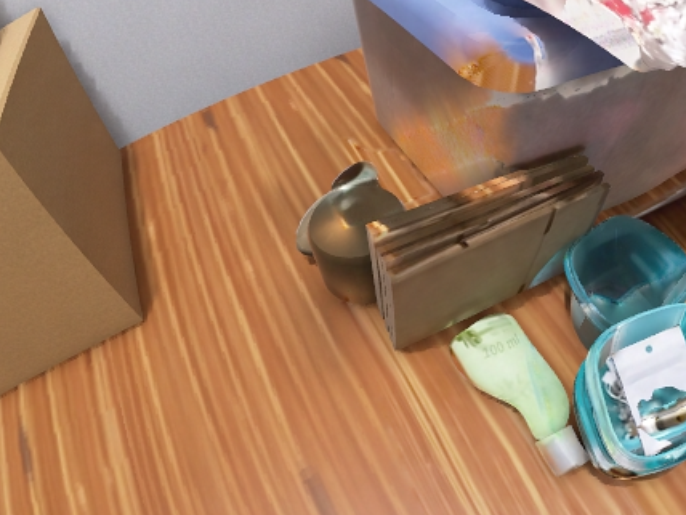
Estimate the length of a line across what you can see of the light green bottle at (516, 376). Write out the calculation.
Physical span ≈ 5.5 cm
Edges: (492, 395), (542, 357)
Apparent span = √((542 - 492)² + (395 - 357)²) = 63 px
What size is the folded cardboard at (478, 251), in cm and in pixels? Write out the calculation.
Physical span ≈ 20.8 cm
Edges: (375, 290), (604, 204)
Apparent span = √((604 - 375)² + (290 - 204)²) = 245 px
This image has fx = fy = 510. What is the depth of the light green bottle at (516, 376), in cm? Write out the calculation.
Depth = focal length · physical span / apparent span = 510 · 5.5 / 63 = 44.5 cm
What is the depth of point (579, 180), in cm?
38.5
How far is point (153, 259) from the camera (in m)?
0.567
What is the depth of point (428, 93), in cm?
45.3
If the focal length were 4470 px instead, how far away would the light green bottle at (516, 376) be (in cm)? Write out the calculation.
Depth = focal length · physical span / apparent span = 4470 · 5.5 / 63 = 390.2 cm
